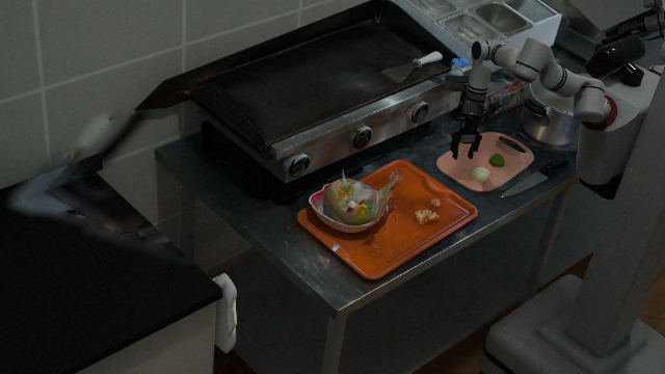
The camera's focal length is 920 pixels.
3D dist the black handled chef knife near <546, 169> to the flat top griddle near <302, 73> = 0.84 metres
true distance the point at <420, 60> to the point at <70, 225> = 1.20 metres
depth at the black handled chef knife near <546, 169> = 2.98 metres
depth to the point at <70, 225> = 2.54 metres
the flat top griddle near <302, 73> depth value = 2.87 metres
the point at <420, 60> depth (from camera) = 2.97 metres
